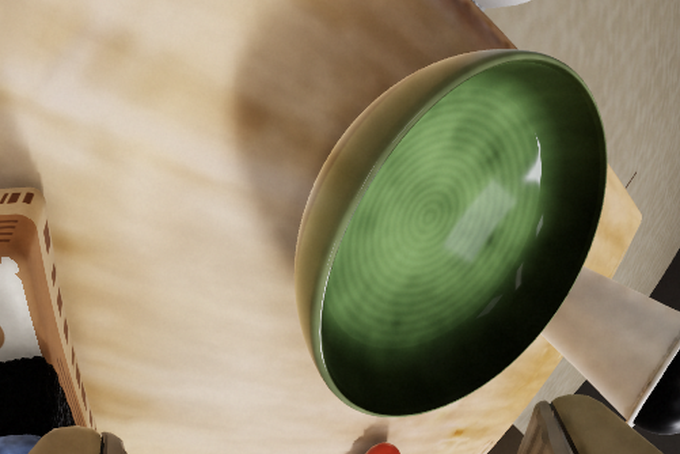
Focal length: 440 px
Input: Is the white cup seen at (637, 344) or the green bowl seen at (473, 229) nearer my end effector?
Output: the green bowl
Input: sideways move needed to align with the spot at (511, 109)?
Output: right by 4.3 inches
Input: How far must you still advance to be level with the spot at (511, 109)?
Output: ~5.3 inches
